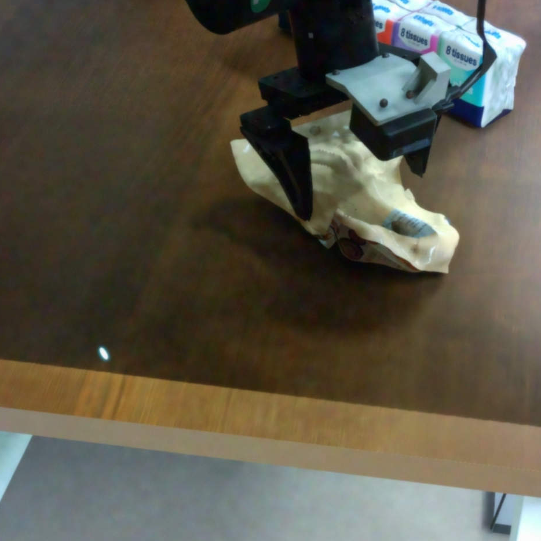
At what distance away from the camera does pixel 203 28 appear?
1062 millimetres

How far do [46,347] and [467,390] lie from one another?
292mm

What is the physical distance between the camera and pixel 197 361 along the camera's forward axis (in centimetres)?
71.3

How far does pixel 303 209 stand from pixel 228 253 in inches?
3.40

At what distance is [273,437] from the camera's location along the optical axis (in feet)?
2.164

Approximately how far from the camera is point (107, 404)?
689mm

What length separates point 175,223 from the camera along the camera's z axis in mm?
827

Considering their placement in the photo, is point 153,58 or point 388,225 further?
point 153,58

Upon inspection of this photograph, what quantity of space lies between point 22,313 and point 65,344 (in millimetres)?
50

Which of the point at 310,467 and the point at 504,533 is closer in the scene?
the point at 310,467

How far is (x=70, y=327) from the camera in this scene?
2.446ft

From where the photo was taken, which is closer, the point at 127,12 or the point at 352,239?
the point at 352,239

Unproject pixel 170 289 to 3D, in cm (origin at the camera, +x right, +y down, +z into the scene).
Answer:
(-7.4, 1.4, 76.9)

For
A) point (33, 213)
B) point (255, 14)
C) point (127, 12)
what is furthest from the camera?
point (127, 12)

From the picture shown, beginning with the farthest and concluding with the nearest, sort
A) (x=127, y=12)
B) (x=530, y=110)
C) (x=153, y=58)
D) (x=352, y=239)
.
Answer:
(x=127, y=12) → (x=153, y=58) → (x=530, y=110) → (x=352, y=239)

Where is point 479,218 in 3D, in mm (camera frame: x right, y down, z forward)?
(162, -40, 808)

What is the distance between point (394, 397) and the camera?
678 millimetres

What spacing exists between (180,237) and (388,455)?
261mm

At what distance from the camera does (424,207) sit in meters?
0.823

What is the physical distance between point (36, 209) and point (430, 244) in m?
0.330

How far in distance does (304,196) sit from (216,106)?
0.832 feet

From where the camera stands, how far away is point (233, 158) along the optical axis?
34.97 inches

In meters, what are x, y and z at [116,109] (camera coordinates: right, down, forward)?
(-0.142, -0.148, 0.957)
